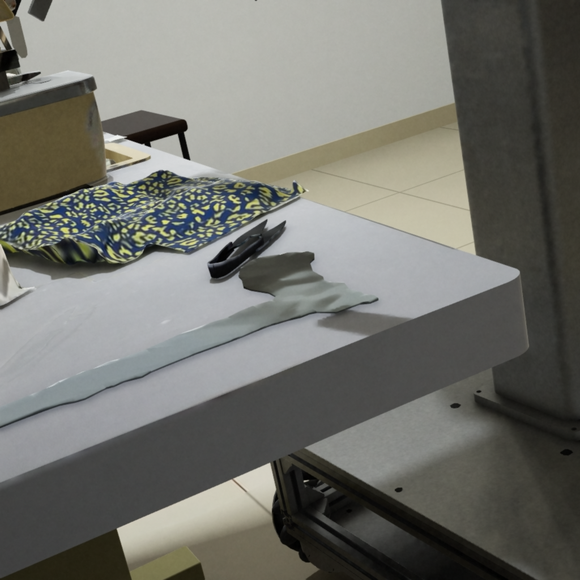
Operator: Work out how far the tan tray at (114, 148) is from the camera's viewpoint. Measure in m. Number only.
Robot: 1.160
Operator: When you look at this picture and think about how far things are from the camera, which would you say is nearer, pixel (171, 339) or pixel (502, 400)?
Robot: pixel (171, 339)
Operator: I want to know how far the fabric strip at (277, 280) is from the camera. Measure in m. Number only.
Robot: 0.657
Operator: Checking: how far is the black thread snips at (220, 264) from my camera right now (m)? Number only.
Robot: 0.684
Operator: Distance of pixel (122, 566) from camera < 0.4 m?
Robot: No
